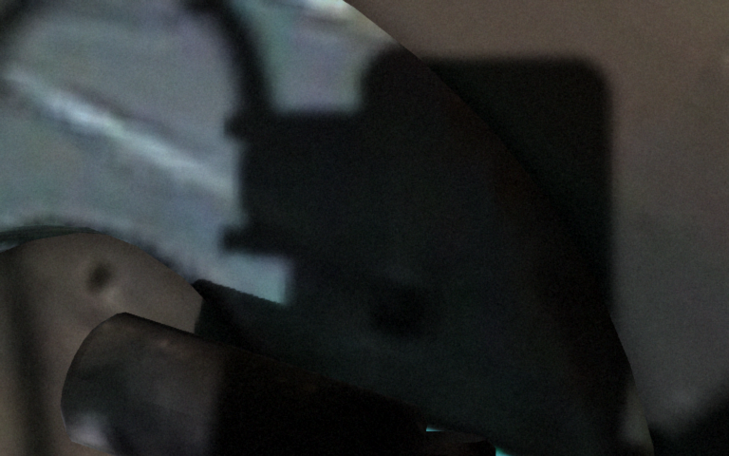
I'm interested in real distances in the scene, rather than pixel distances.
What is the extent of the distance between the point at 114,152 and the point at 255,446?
7.0cm

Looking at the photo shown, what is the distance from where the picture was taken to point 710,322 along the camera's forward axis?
13.5cm

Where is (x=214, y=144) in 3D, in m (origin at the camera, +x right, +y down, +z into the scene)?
(-0.025, -0.014, 0.133)

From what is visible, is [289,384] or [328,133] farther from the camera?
[328,133]

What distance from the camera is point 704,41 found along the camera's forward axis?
0.14m

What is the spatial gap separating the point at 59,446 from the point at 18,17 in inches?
3.09

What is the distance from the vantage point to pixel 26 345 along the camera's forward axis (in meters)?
0.15

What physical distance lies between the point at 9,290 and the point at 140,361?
7.8 cm

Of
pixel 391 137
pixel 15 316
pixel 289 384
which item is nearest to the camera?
pixel 289 384

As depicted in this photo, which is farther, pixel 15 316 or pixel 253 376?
pixel 15 316

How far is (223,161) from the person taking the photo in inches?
5.23

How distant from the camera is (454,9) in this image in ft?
0.48

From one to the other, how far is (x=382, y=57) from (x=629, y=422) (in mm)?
69

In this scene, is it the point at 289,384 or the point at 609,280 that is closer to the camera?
the point at 289,384

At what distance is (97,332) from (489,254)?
0.203 feet

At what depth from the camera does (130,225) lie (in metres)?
0.13

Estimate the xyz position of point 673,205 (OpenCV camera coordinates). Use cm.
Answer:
(5.4, -0.4, 13.8)

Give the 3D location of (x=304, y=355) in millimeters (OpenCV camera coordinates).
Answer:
(-10, 21, 128)

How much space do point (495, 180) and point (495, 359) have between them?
2.8 cm

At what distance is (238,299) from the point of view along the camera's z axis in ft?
0.43

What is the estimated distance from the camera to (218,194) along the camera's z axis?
0.13 metres

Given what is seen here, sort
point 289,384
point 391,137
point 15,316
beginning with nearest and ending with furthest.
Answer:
point 289,384 → point 391,137 → point 15,316

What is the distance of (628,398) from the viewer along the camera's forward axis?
12.0 centimetres
